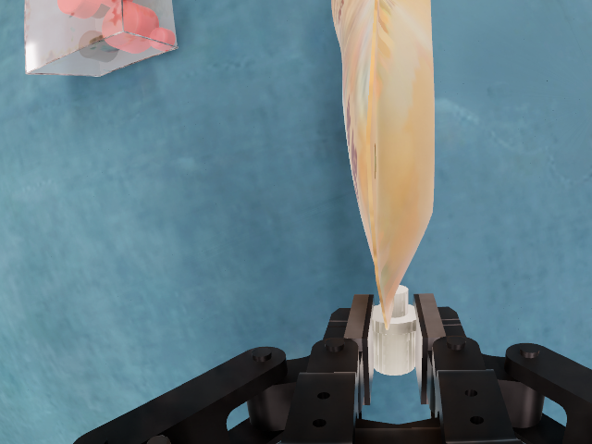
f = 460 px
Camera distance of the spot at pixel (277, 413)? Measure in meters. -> 0.110 m
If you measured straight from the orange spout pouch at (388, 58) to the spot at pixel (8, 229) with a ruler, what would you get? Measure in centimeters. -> 41.2 cm
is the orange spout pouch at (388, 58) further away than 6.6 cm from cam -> yes
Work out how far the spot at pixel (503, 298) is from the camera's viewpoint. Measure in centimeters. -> 31.0 cm
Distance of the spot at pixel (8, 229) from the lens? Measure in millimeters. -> 380 mm
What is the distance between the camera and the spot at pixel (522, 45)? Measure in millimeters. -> 274 mm
